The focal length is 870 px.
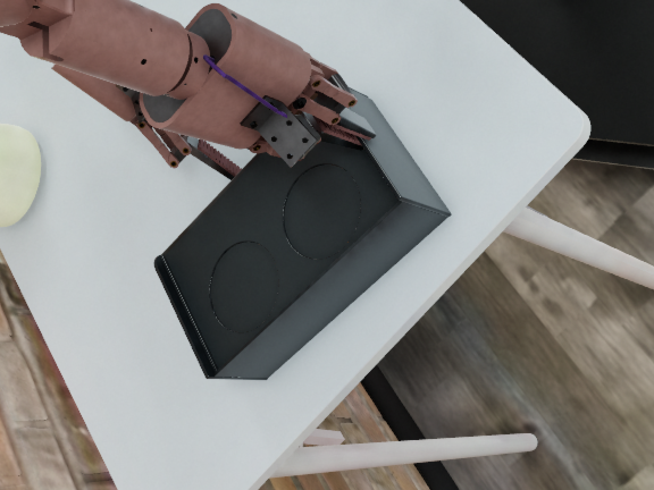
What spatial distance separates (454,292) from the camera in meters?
1.570

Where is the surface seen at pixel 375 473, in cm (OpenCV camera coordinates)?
(7.6, 36.1, 137.3)

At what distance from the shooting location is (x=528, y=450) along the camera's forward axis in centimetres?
142.2

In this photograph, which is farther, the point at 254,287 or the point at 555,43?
the point at 555,43

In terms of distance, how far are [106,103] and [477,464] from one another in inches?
38.96

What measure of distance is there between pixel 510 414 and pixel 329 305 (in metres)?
0.812

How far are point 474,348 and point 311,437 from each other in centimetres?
60.7

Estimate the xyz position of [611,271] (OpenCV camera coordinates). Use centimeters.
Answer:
(33.9, 3.2, 103.7)

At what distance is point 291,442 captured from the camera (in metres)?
0.800

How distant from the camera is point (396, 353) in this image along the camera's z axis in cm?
162.4

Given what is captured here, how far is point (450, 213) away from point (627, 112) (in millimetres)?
473

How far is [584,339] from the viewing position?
141.8 cm

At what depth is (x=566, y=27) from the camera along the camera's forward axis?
3.790 feet

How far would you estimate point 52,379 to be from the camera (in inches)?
41.01

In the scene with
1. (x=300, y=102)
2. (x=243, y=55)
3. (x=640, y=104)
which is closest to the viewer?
(x=243, y=55)

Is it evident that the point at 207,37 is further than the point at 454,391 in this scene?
No

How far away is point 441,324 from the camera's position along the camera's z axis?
5.174 feet

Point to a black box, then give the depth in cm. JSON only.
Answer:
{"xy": [266, 246], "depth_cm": 75.7}
